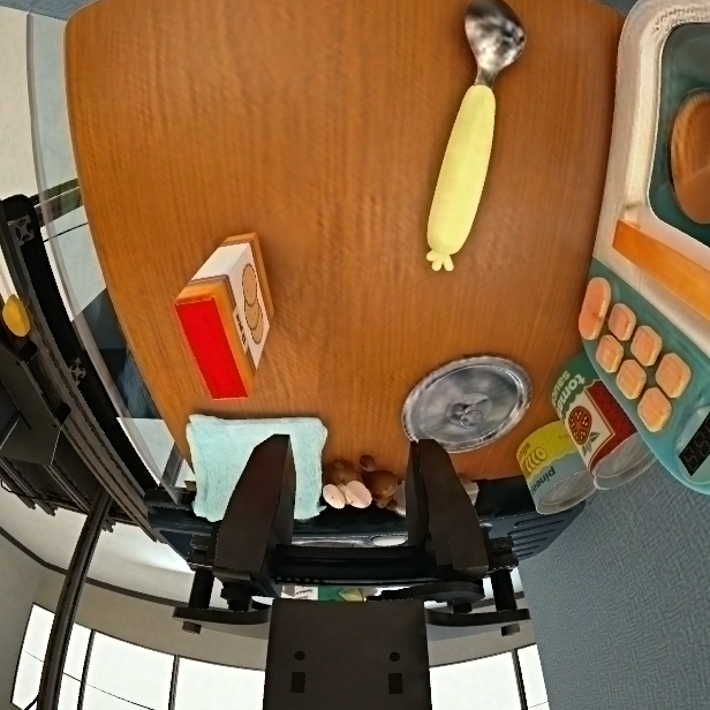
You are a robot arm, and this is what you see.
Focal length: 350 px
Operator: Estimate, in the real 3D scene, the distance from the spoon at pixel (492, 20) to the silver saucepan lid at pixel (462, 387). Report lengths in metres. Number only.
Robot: 0.218
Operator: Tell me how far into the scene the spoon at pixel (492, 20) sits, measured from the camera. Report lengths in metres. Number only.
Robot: 0.093
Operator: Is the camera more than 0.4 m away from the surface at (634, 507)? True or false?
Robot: false
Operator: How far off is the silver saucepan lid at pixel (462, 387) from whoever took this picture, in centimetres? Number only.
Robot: 23.4
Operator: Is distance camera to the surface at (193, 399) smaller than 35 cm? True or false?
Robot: true
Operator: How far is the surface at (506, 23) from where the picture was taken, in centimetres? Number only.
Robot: 9.4
